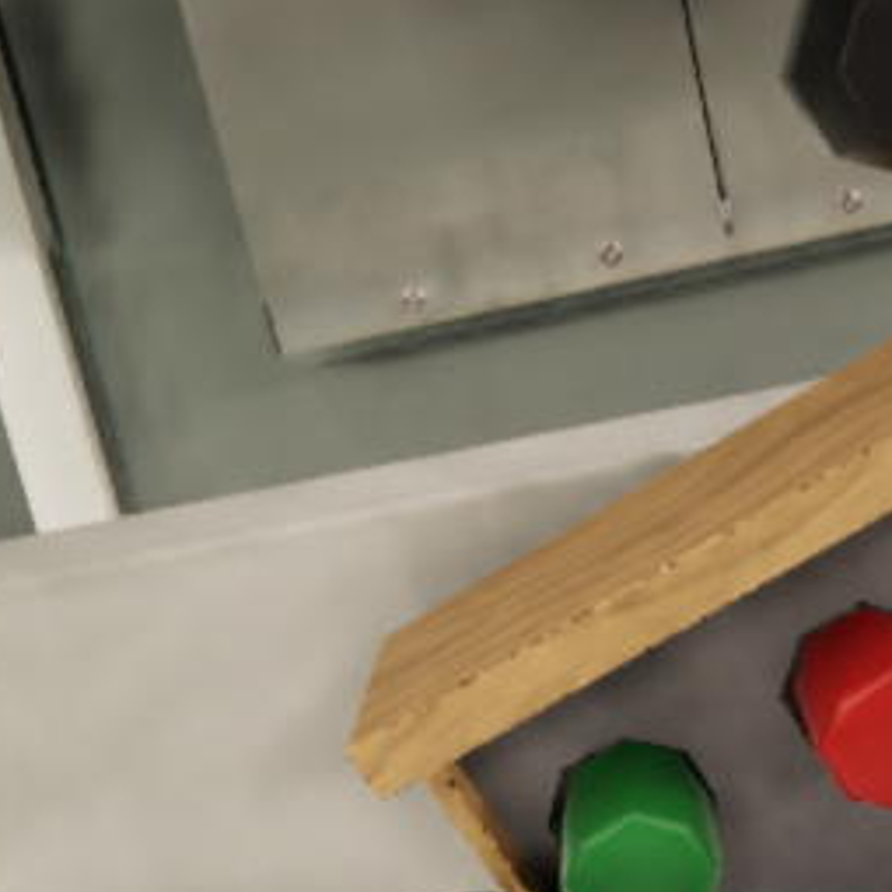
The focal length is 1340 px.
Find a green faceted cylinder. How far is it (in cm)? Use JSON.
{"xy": [666, 848], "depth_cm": 15.8}
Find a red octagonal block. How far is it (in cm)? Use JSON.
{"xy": [869, 711], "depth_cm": 15.4}
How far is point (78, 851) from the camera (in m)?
0.20
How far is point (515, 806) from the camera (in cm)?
17.4
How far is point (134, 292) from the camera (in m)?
1.04
